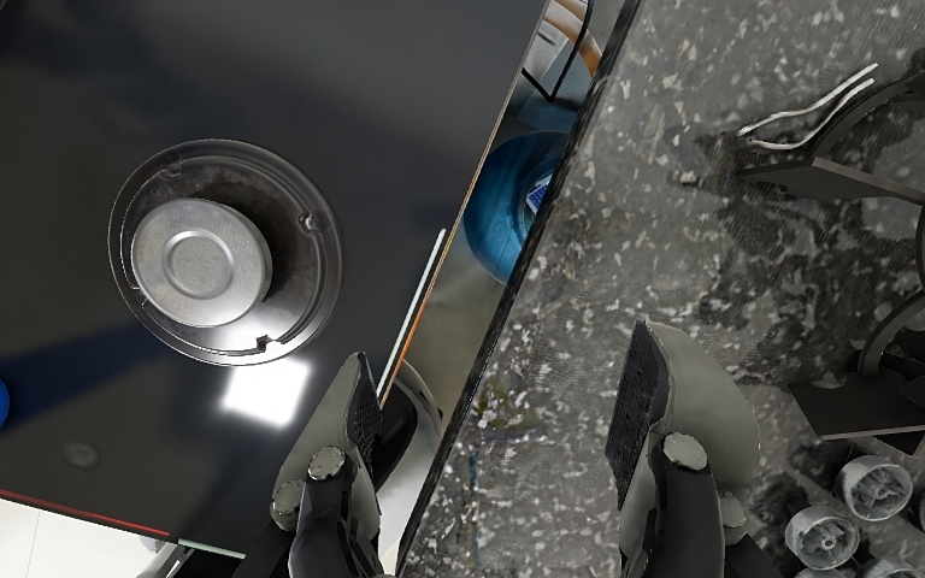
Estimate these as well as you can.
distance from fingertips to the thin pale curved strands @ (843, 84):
25.5 cm
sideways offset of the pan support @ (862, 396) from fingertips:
right 22.2 cm
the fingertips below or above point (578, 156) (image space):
below
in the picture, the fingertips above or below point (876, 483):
above
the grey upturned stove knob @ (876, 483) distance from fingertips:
30.1 cm
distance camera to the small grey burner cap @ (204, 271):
20.9 cm
